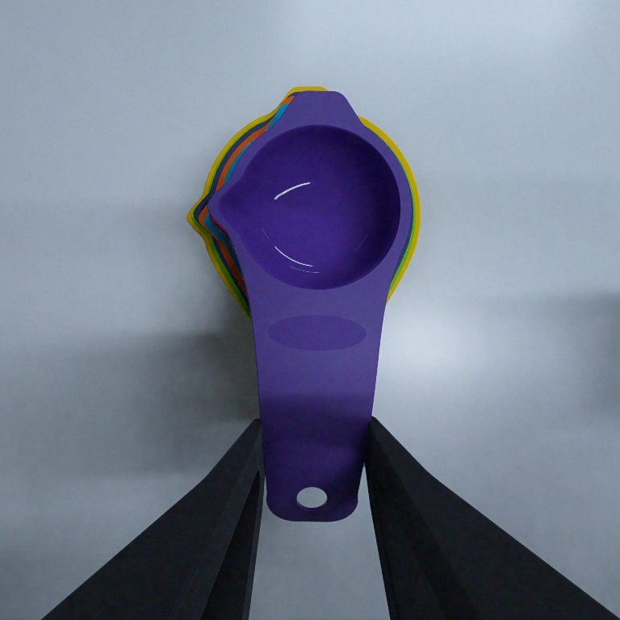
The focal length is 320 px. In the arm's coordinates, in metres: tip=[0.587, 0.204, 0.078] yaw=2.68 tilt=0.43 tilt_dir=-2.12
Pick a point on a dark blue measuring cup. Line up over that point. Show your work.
Dark blue measuring cup: pixel (229, 152)
Spot straight below the gripper: (312, 419)
Offset right in the image ≈ -0.028 m
Offset up in the image ≈ 0.098 m
Image right, in the arm's axes = (cos(yaw), sin(yaw)) = (cos(2.68), sin(2.68)) = (-0.895, 0.445)
Image up, in the arm's axes = (-sin(yaw), cos(yaw)) = (-0.445, -0.895)
Move = offset right · image right + offset up · image up = -0.028 · (-0.895, 0.445) + 0.098 · (-0.445, -0.895) = (-0.019, -0.100) m
Target = tip + move = (0.587, 0.204) + (-0.019, -0.100) = (0.568, 0.104) m
Distance to move = √((-0.019)² + (-0.100)²) = 0.102 m
Lined up before moving (within 0.02 m)? 0.102 ≥ 0.02, so no
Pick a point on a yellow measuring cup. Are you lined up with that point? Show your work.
Yellow measuring cup: pixel (190, 221)
Spot straight below the gripper: (312, 419)
Offset right in the image ≈ -0.045 m
Offset up in the image ≈ 0.074 m
Image right, in the arm's axes = (cos(yaw), sin(yaw)) = (cos(2.68), sin(2.68)) = (-0.895, 0.445)
Image up, in the arm's axes = (-sin(yaw), cos(yaw)) = (-0.445, -0.895)
Move = offset right · image right + offset up · image up = -0.045 · (-0.895, 0.445) + 0.074 · (-0.445, -0.895) = (0.007, -0.086) m
Target = tip + move = (0.587, 0.204) + (0.007, -0.086) = (0.594, 0.118) m
Distance to move = √(0.007² + (-0.086)²) = 0.086 m
Lined up (within 0.02 m)? 0.086 ≥ 0.02, so no
